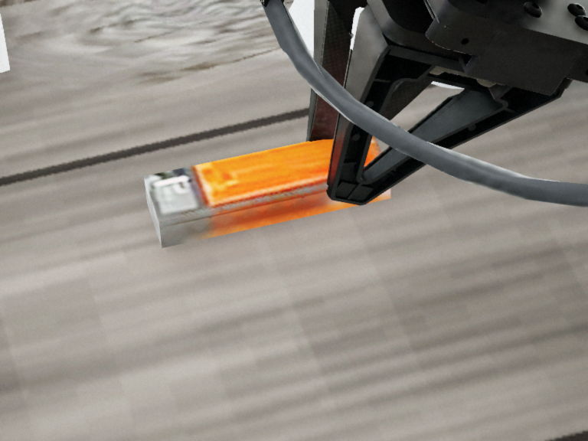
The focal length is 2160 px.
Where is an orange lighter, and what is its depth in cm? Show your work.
Pixel: (234, 192)
Opposite edges: (241, 155), (257, 227)
Span in pixels = √((257 - 241)² + (227 - 155)²) = 74 px
Physical span ≈ 2.5 cm
Depth = focal length × physical span / span in pixels = 2160 × 2.5 / 74 = 73.0 cm
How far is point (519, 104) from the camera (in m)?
0.673
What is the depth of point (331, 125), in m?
0.707
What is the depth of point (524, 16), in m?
0.622
